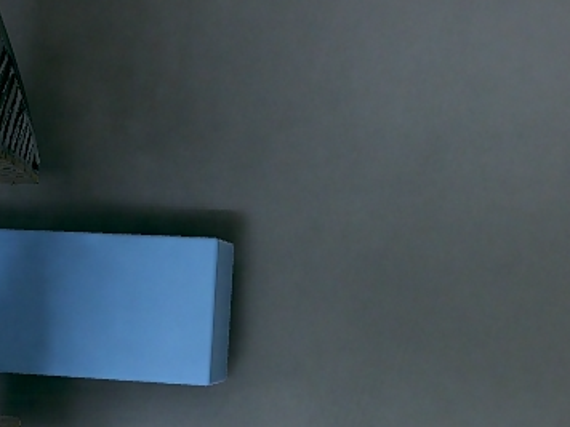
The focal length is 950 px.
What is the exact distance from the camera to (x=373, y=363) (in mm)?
190

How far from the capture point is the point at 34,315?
18.8 centimetres

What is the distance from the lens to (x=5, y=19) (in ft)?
0.700

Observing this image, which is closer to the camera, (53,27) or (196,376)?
(196,376)

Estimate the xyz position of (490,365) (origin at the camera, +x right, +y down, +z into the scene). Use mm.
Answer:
(41, 30, 186)

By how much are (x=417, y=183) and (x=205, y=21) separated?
0.057 meters

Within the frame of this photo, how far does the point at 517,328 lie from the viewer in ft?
0.610

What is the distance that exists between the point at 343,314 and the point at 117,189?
0.181ft

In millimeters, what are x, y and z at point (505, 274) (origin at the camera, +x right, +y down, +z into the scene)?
(44, 12, 188)

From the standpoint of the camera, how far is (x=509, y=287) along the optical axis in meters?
0.187

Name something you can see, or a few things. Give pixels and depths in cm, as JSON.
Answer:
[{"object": "blue block", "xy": [156, 322], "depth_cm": 18.4}]

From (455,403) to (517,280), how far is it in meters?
0.027

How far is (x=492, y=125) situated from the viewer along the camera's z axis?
7.53 inches

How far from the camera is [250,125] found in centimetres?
20.0

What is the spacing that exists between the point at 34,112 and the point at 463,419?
112 mm

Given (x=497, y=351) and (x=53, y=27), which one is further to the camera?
(x=53, y=27)

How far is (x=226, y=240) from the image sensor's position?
0.199 metres
